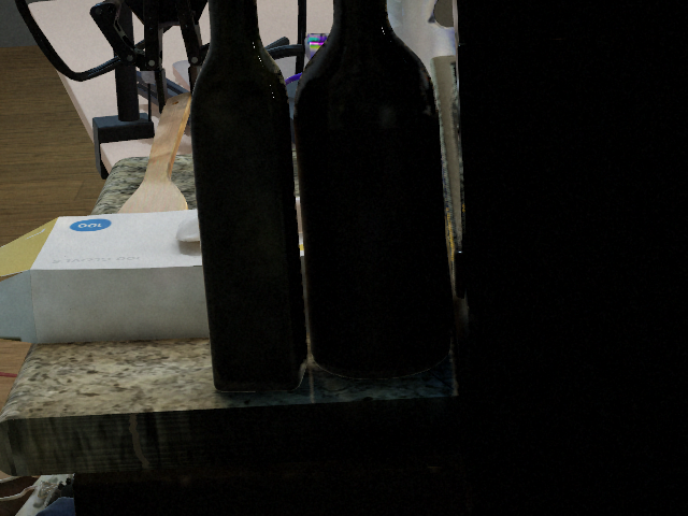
Seen from the camera, which is farther off, the olive oil bottle located at (370, 310) or the surface at (180, 2)?
the surface at (180, 2)
Which is at a greater distance from the camera, the surface at (84, 40) or the surface at (429, 305)?
the surface at (84, 40)
Say how far the olive oil bottle located at (370, 310) is from the dark bottle located at (274, 331). Report lengths in m.
0.06 meters
The dark bottle located at (274, 331) closer than 2 meters to the lens?
yes
camera to the surface at (91, 428) distance pls
Report lengths in m.
1.22 meters
Give me the range from the camera to the surface at (679, 3). Report lengths in m.
1.15 meters
how far apart the surface at (84, 40) and the surface at (679, 3)
Report lengths in m.
1.77 meters
